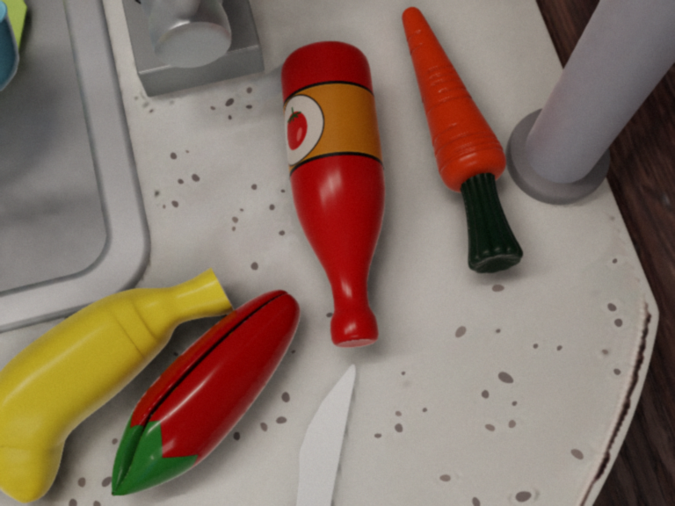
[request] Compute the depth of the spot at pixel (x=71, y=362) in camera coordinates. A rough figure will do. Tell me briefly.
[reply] Looks like 26 centimetres.
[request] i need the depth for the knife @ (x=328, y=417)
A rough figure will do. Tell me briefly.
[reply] I'd say 28 centimetres.
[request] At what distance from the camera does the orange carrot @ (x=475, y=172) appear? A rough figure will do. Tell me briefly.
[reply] Somewhere near 29 centimetres.
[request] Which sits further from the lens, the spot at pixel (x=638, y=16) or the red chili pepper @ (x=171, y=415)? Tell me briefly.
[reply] Farther: the red chili pepper @ (x=171, y=415)
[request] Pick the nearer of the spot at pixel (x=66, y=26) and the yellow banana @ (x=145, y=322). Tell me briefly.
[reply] The yellow banana @ (x=145, y=322) is nearer the lens.
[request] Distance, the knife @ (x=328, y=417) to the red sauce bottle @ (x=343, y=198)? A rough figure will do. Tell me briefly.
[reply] About 8 centimetres, straight-line.
